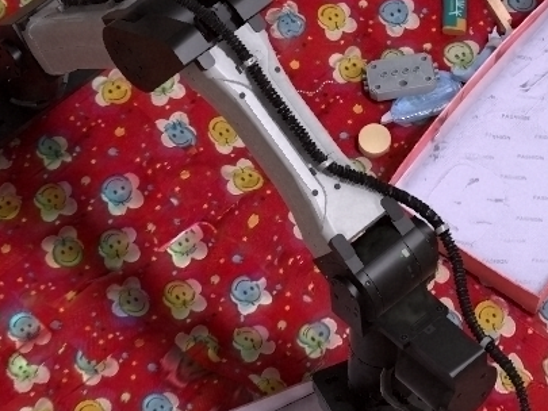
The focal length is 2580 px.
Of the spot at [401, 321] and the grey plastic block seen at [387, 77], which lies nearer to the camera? the spot at [401, 321]
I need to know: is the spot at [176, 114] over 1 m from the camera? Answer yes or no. yes
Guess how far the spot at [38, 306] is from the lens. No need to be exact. 2.3 m
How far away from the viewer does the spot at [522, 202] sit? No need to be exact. 2.3 m
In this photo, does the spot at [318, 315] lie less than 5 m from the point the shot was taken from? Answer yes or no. yes
